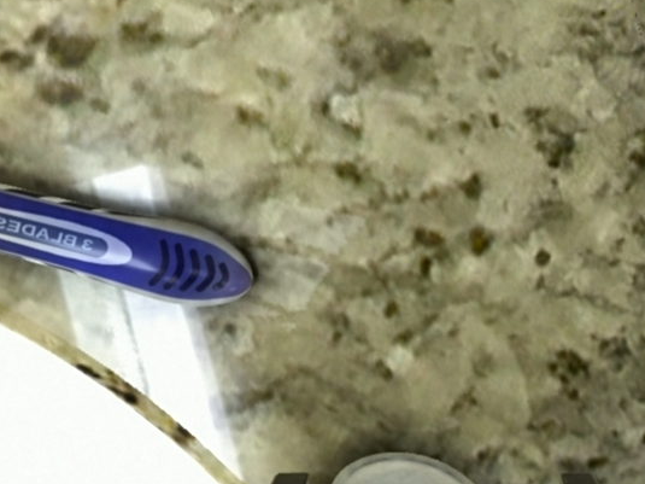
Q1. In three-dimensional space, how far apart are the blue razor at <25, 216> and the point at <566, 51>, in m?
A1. Approximately 0.120 meters

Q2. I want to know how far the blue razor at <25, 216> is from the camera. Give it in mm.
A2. Approximately 182 millimeters

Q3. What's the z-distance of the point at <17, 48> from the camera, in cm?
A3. Approximately 19.6 centimeters

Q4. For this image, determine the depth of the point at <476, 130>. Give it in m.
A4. Approximately 0.188 meters

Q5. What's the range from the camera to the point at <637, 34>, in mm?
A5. Approximately 182 millimeters

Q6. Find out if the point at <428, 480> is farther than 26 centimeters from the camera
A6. No

